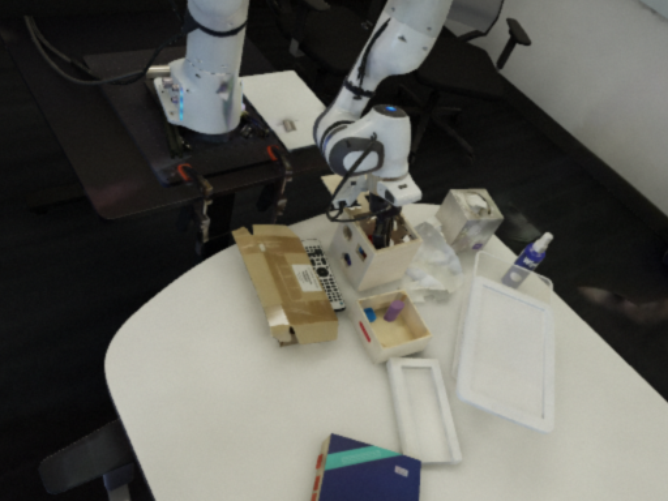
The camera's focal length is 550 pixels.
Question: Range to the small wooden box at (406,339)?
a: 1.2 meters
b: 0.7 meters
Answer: a

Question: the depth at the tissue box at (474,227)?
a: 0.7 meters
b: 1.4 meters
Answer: b

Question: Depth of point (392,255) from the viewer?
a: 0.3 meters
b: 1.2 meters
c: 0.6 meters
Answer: b

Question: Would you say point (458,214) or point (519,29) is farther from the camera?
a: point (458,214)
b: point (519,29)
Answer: b

